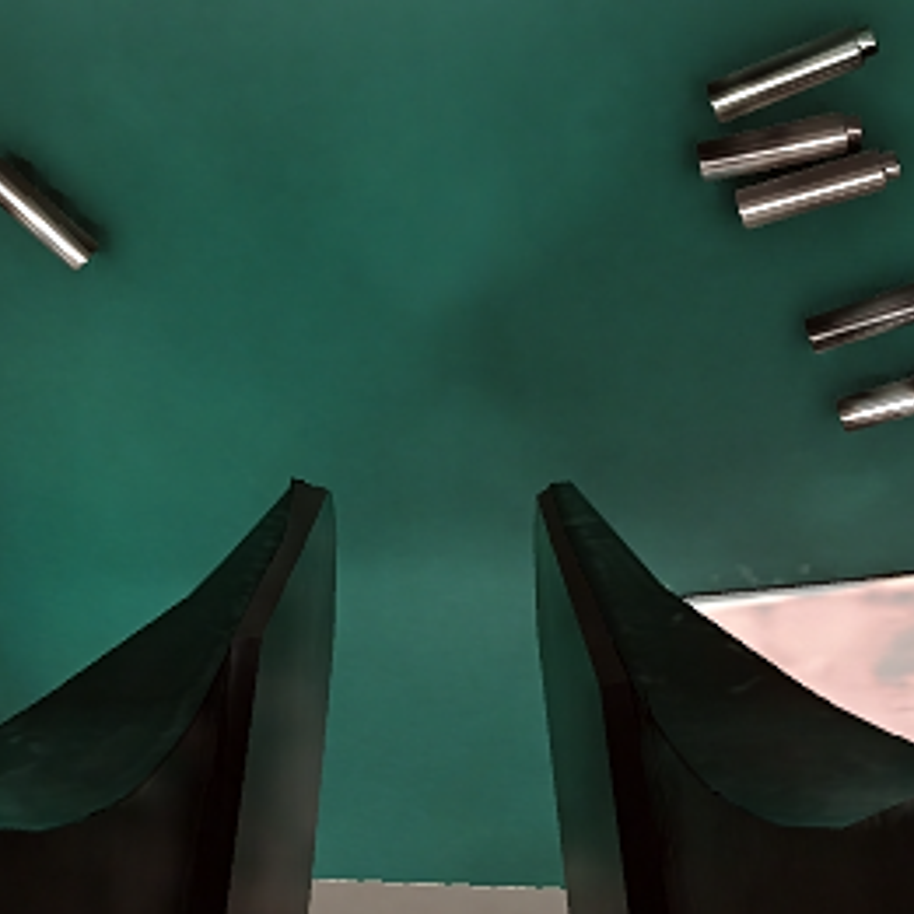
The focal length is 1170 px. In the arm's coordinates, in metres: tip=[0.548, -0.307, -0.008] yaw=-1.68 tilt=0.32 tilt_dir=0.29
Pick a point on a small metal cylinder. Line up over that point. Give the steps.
Small metal cylinder: at (61, 232)
Going straight down, the gripper lands at: (463, 291)
Gap right in the picture ≈ -0.060 m
Gap up in the picture ≈ 0.011 m
Picture right, in the arm's axes = (cos(yaw), sin(yaw)) = (cos(-1.68), sin(-1.68)) = (-0.109, -0.994)
Picture up, in the arm's axes = (-sin(yaw), cos(yaw)) = (0.994, -0.109)
Move = gap right × picture right + gap up × picture up = -0.060 × (-0.109, -0.994) + 0.011 × (0.994, -0.109) = (0.017, 0.058) m
Target = tip + move = (0.548, -0.307) + (0.017, 0.058) = (0.565, -0.249) m
Distance to move = √(0.017² + 0.058²) = 0.060 m
Already lined up (within 0.02 m)? 0.060 ≥ 0.02, so no
